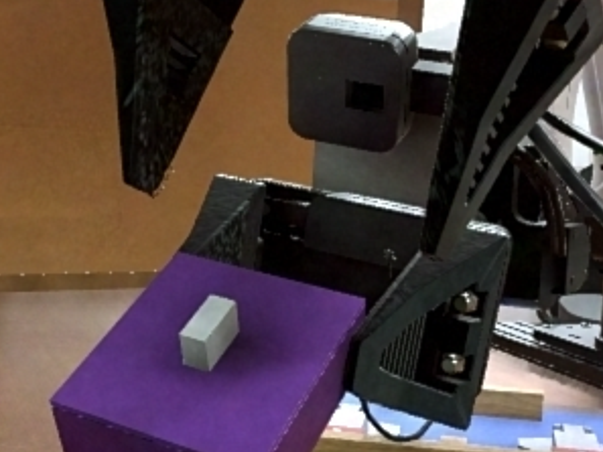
| more remote of the purple square block at (222, 424) and the surface at (9, 236) | The surface at (9, 236). |
| the surface at (29, 309)-the surface at (299, 422) closer to camera | The surface at (299, 422). |
| depth at the surface at (179, 446) | 255 millimetres. |
| the surface at (581, 187) to the purple square block at (222, 424) dist | 151 millimetres. |
